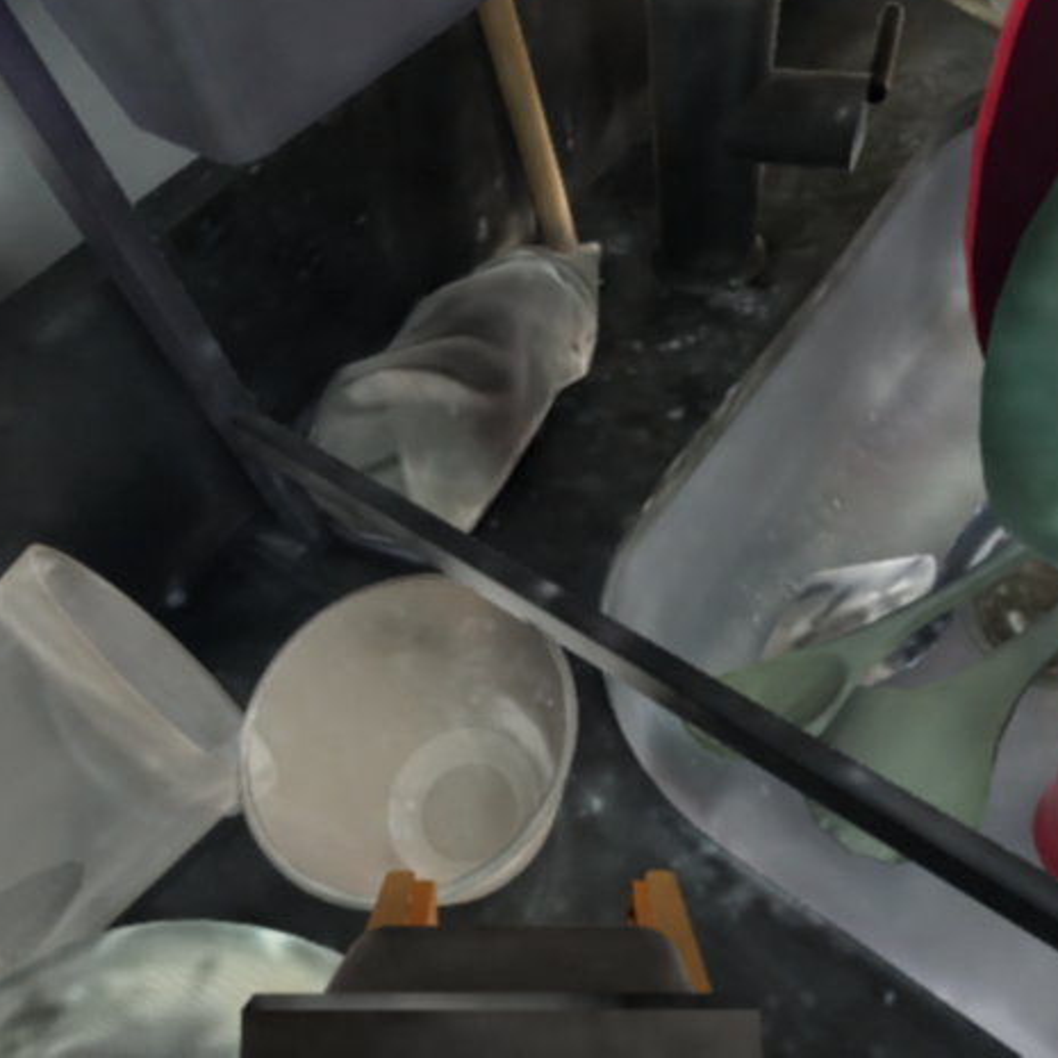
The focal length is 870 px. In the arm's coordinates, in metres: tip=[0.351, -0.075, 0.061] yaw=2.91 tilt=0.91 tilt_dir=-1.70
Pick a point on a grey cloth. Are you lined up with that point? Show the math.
Grey cloth: at (469, 335)
Where the gripper would land if lowered straight down: (598, 998)
Offset right in the picture ≈ -0.032 m
Offset up in the picture ≈ 0.195 m
Picture right, in the arm's axes = (cos(yaw), sin(yaw)) = (cos(2.91), sin(2.91)) = (-0.973, 0.230)
Picture up, in the arm's axes = (-sin(yaw), cos(yaw)) = (-0.230, -0.973)
Move = offset right · picture right + offset up · picture up = -0.032 · (-0.973, 0.230) + 0.195 · (-0.230, -0.973) = (-0.014, -0.197) m
Target = tip + move = (0.351, -0.075) + (-0.014, -0.197) = (0.337, -0.272) m
Length of the move = √((-0.014)² + (-0.197)²) = 0.197 m
Lined up (within 0.02 m)? 0.197 ≥ 0.02, so no
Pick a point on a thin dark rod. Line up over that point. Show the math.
Thin dark rod: at (881, 85)
Where the gripper would land if lowered straight down: (598, 998)
Offset right in the picture ≈ 0.114 m
Offset up in the picture ≈ 0.261 m
Picture right, in the arm's axes = (cos(yaw), sin(yaw)) = (cos(2.91), sin(2.91)) = (-0.973, 0.230)
Picture up, in the arm's axes = (-sin(yaw), cos(yaw)) = (-0.230, -0.973)
Move = offset right · picture right + offset up · picture up = 0.114 · (-0.973, 0.230) + 0.261 · (-0.230, -0.973) = (-0.171, -0.228) m
Target = tip + move = (0.351, -0.075) + (-0.171, -0.228) = (0.180, -0.303) m
Length of the move = √((-0.171)² + (-0.228)²) = 0.285 m
Already lined up (within 0.02 m)? 0.285 ≥ 0.02, so no
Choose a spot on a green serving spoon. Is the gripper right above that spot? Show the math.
Green serving spoon: at (779, 685)
Where the gripper would land if lowered straight down: (598, 998)
Offset right in the picture ≈ 0.072 m
Offset up in the picture ≈ 0.124 m
Picture right, in the arm's axes = (cos(yaw), sin(yaw)) = (cos(2.91), sin(2.91)) = (-0.973, 0.230)
Picture up, in the arm's axes = (-sin(yaw), cos(yaw)) = (-0.230, -0.973)
Move = offset right · picture right + offset up · picture up = 0.072 · (-0.973, 0.230) + 0.124 · (-0.230, -0.973) = (-0.099, -0.104) m
Target = tip + move = (0.351, -0.075) + (-0.099, -0.104) = (0.252, -0.179) m
Length of the move = √((-0.099)² + (-0.104)²) = 0.144 m
Lined up (within 0.02 m)? 0.144 ≥ 0.02, so no
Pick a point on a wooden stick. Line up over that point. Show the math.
Wooden stick: at (560, 221)
Where the gripper would land if lowered straight down: (598, 998)
Offset right in the picture ≈ -0.002 m
Offset up in the picture ≈ 0.277 m
Picture right, in the arm's axes = (cos(yaw), sin(yaw)) = (cos(2.91), sin(2.91)) = (-0.973, 0.230)
Picture up, in the arm's axes = (-sin(yaw), cos(yaw)) = (-0.230, -0.973)
Move = offset right · picture right + offset up · picture up = -0.002 · (-0.973, 0.230) + 0.277 · (-0.230, -0.973) = (-0.062, -0.270) m
Target = tip + move = (0.351, -0.075) + (-0.062, -0.270) = (0.289, -0.345) m
Length of the move = √((-0.062)² + (-0.270)²) = 0.277 m
Already lined up (within 0.02 m)? 0.277 ≥ 0.02, so no
